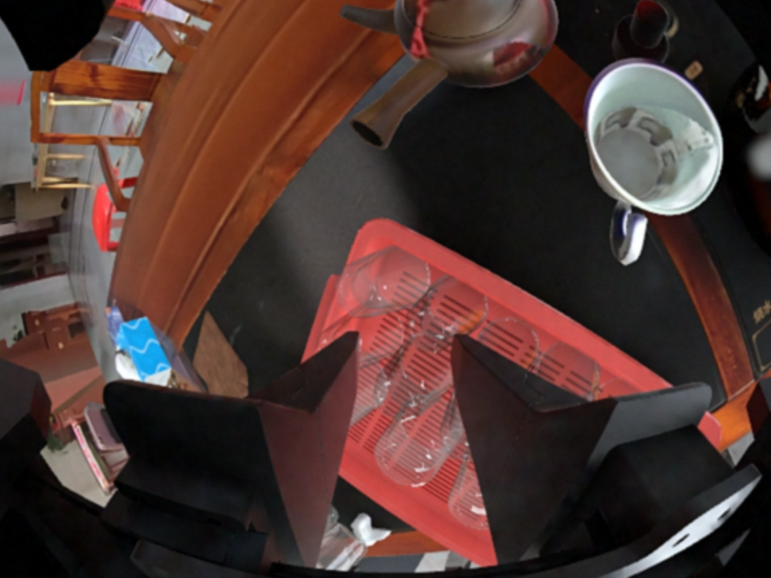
For a straight-on approach to the red tray seen at [465, 270], what lateral and vertical repositioning does the gripper need first (cm)? No need to be exact. -> 4cm to the right and 0cm up, roughly.
Move the end effector until it points at the point at [402, 95] — how far in each direction, sideways and vertical (cm)? No need to be exact. -> Roughly 0cm to the right and 11cm up.
The gripper must shift which way to line up with the brown clay teapot seen at [530, 19], left or right? -> Right!
Please estimate how far the red tray seen at [465, 270] lies ahead of the gripper tips along its pointing axis. In cm, please. No need to be exact. -> About 9cm along the axis.
